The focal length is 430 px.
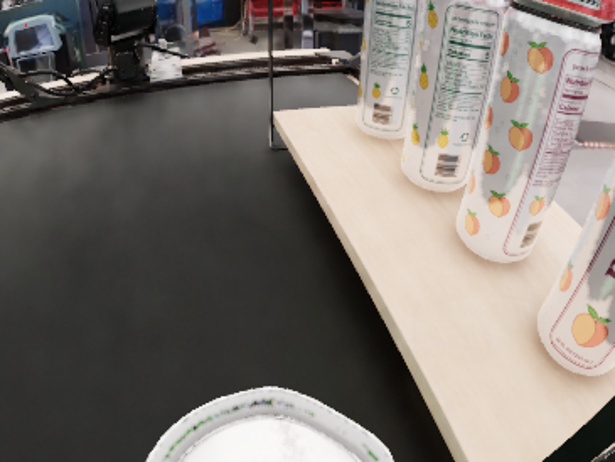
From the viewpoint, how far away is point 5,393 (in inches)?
8.19

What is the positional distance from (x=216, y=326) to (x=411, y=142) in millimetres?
194

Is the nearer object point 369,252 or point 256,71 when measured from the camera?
point 369,252

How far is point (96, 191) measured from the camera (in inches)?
15.24

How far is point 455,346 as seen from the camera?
8.29 inches

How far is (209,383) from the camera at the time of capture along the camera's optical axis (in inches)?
9.25

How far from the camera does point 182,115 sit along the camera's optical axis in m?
0.533

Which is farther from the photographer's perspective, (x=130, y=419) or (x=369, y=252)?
(x=369, y=252)

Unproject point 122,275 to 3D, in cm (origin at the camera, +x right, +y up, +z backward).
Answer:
(-13.8, -3.4, -29.9)

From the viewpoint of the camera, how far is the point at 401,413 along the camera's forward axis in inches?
8.88

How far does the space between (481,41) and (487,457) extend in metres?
0.241

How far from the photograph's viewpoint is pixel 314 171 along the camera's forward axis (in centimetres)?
34.1

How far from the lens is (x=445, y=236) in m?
0.283

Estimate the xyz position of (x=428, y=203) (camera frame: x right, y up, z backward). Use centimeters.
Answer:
(9.1, 2.1, -31.4)

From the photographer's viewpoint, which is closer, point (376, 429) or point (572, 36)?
point (572, 36)

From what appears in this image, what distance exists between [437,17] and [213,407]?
265 millimetres

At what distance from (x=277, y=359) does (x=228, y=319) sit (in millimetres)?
45
